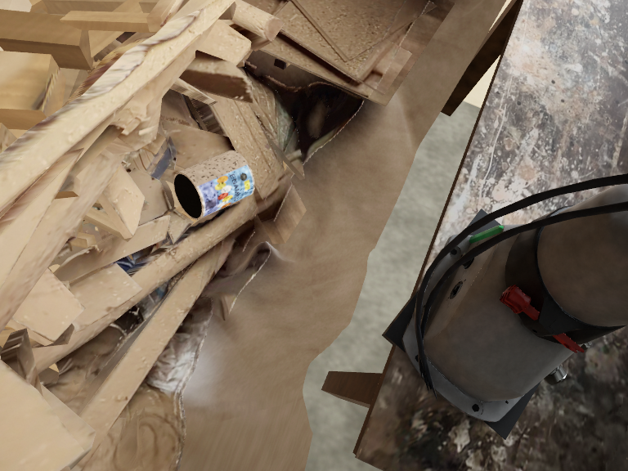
### how far away is the wood board near (289, 50) from the camera in this shot
(in inches) Return JSON.
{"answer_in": 38.7}

### Looking at this photo, what's the depth of the short wood lath near (151, 228) in inches? Return JSON.
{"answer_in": 32.9}

### Depth of the tin can near (217, 189) from the viewer in inches? Return JSON.
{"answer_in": 34.1}

### Could you estimate how far the surface at (373, 186) is from the camera in inches? Return JSON.
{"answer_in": 44.8}

### farther from camera: the surface at (225, 91) or the brown flat scrap near (373, 74)? Return JSON.
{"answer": "brown flat scrap near (373, 74)"}

### Give me the range from the camera to the long wood plank near (117, 91). (in inches) Return JSON.
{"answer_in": 18.6}

### The surface at (99, 37) and the surface at (262, 285): which one is nearer to the camera? Return JSON.
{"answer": "surface at (99, 37)"}

